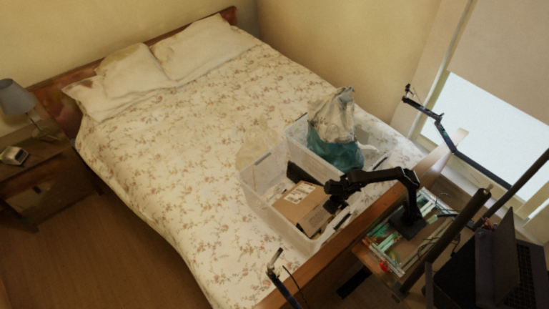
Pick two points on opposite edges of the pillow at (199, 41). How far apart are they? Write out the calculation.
Actual span ≈ 41.2 cm
Edge pixels: (190, 24), (214, 67)
Span in the image = √((214 - 190)² + (67 - 24)²) = 49 px
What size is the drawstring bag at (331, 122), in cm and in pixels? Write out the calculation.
Actual span ≈ 27.2 cm
Edge pixels: (331, 93), (331, 142)
Span in the image = 142 - 93 = 49 px
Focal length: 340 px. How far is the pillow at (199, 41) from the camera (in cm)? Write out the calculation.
Depth = focal length × actual span / span in the image = 340 × 41.2 / 49 = 285.9 cm
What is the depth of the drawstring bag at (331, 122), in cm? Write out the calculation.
Depth = focal length × actual span / span in the image = 340 × 27.2 / 49 = 188.7 cm
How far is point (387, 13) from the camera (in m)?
2.148
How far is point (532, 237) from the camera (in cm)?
201.9
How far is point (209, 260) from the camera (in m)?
1.659
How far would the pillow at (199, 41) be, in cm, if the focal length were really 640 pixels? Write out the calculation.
Depth = focal length × actual span / span in the image = 640 × 41.2 / 49 = 538.1 cm
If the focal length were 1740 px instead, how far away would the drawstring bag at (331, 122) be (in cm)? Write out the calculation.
Depth = focal length × actual span / span in the image = 1740 × 27.2 / 49 = 965.9 cm
